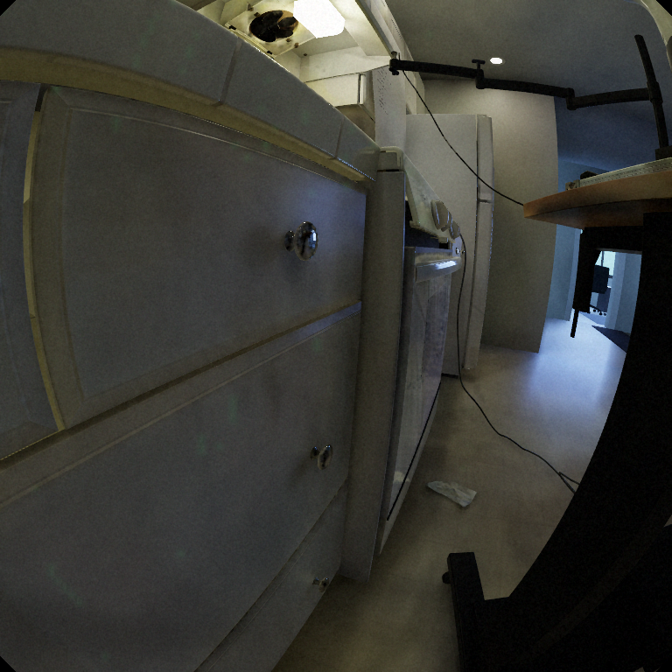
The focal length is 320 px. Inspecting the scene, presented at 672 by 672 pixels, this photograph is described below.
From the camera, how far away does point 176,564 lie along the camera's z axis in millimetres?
164

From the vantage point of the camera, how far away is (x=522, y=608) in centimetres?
28.9

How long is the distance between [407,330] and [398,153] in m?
0.241

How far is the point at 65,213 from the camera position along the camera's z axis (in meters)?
0.090

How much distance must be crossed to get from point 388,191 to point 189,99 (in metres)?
0.297

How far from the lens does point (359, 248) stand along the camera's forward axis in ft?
1.275

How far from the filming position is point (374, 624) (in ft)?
1.709

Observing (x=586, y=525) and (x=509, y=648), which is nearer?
(x=586, y=525)

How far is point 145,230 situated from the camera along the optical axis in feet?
0.427

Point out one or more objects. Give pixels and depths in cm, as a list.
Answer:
- counter drawer (111, 233): 11.3 cm
- tissue (455, 493): 95.0 cm
- oven door (424, 290): 52.1 cm

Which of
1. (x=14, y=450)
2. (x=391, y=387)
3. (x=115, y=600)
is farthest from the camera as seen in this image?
(x=391, y=387)

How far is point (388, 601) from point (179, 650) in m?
0.626

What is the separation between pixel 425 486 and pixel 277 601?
80.6 cm

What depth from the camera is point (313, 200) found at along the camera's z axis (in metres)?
0.269

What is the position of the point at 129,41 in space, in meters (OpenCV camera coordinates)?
(-0.091, -0.131, 0.077)

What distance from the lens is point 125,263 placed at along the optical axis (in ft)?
0.407

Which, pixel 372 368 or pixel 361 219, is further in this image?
pixel 372 368

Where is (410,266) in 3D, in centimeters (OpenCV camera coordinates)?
(10.0, -9.3, 41.3)
